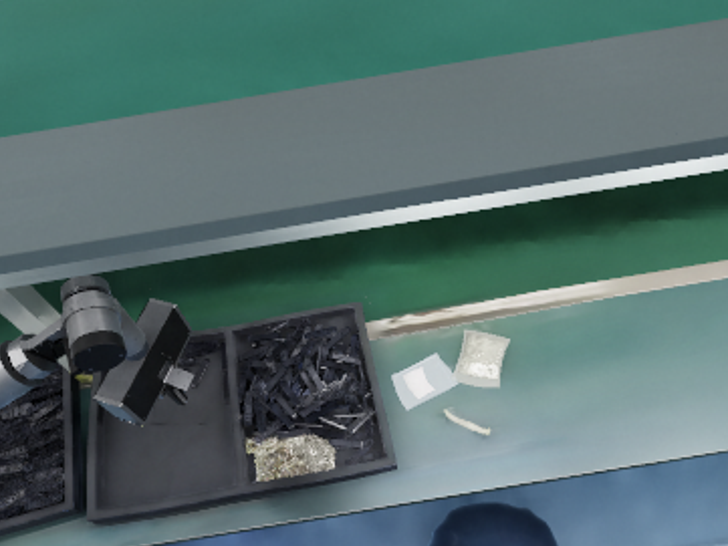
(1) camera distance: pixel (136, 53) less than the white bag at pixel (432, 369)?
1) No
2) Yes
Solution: 2
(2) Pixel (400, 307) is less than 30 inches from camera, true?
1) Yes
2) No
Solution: 2
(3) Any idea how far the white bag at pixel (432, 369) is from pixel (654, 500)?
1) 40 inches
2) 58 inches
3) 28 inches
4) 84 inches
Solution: 1
